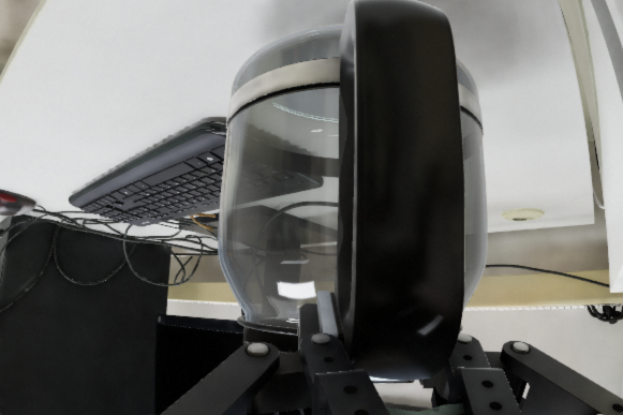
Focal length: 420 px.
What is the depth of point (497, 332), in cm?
72.8
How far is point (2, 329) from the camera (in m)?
0.746
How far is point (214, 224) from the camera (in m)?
0.750
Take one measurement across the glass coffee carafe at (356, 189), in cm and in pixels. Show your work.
Actual size ≈ 12.7 cm
Edges: (220, 189), (485, 189)
Size in the image = 485 - 220 = 265 px
